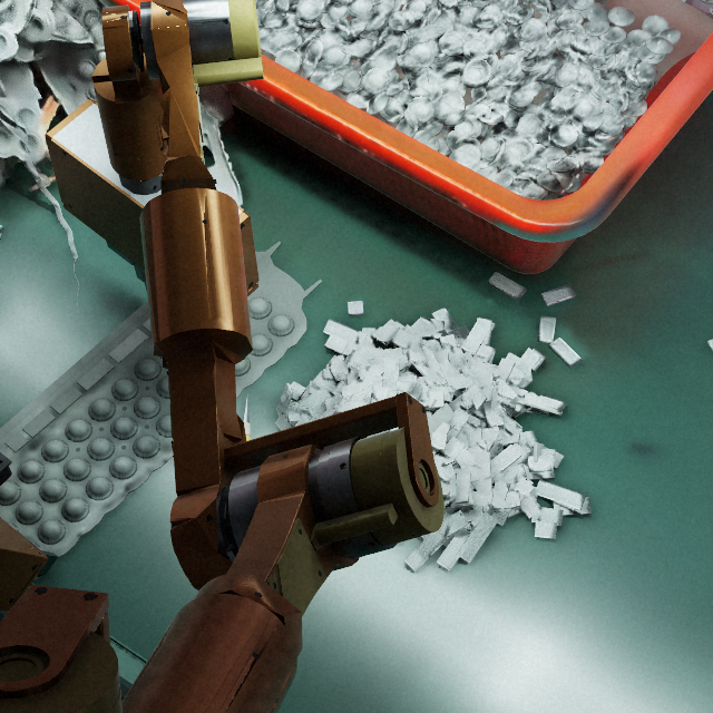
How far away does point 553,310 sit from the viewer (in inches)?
63.80

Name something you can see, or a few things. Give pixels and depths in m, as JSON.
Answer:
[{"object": "red plastic basket", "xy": [368, 158], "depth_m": 1.636}]

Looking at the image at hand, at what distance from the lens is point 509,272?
1640mm

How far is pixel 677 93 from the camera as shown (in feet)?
5.119

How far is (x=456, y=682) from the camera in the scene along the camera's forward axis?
1.460 metres

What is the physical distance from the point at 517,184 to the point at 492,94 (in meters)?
0.096

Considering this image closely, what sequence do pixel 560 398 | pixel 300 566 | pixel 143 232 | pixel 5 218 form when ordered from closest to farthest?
pixel 300 566
pixel 143 232
pixel 560 398
pixel 5 218

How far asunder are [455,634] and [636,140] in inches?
14.56

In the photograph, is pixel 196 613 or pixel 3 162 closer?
pixel 196 613

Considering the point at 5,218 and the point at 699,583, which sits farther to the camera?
the point at 5,218

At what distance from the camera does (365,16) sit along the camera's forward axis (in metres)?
1.643

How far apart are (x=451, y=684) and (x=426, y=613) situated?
0.056 meters

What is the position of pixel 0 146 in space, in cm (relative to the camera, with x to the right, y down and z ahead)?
(-27.1, -16.0, 165.7)

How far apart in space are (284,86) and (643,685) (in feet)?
1.626

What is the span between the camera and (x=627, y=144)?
1536mm

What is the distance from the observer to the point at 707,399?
1.574 metres

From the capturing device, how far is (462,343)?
1598 mm

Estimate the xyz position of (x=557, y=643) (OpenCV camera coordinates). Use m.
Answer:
(0.136, 0.194, 1.473)
